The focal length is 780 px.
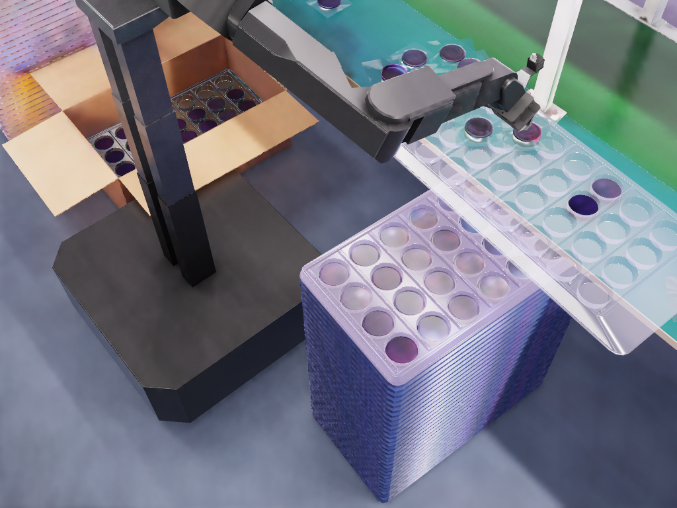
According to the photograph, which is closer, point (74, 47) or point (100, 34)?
point (100, 34)

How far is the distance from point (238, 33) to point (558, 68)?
2.486 ft

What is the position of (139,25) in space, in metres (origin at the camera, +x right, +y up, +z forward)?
(-0.372, 0.426, 1.448)

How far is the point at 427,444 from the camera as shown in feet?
6.134

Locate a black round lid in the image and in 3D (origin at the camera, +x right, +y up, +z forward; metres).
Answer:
(467, 134), at (0.283, 0.263, 1.709)

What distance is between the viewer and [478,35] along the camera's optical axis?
1971 mm

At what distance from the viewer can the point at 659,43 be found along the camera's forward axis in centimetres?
194.6

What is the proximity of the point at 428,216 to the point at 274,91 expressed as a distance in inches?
44.75

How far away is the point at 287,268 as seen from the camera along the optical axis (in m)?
2.170

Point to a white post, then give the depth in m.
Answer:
(542, 86), 1.760 m

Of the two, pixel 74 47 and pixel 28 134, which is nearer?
pixel 28 134

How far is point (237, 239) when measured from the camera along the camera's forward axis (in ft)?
7.314

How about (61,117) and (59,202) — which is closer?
(59,202)

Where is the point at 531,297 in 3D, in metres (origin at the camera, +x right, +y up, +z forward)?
(0.395, -0.089, 1.593)

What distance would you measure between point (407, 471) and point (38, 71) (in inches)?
71.30

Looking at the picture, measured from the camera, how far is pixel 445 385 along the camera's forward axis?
1651 mm

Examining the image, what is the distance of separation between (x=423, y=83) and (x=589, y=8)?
93.7cm

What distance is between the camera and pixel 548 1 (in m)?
2.047

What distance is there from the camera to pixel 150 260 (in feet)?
7.183
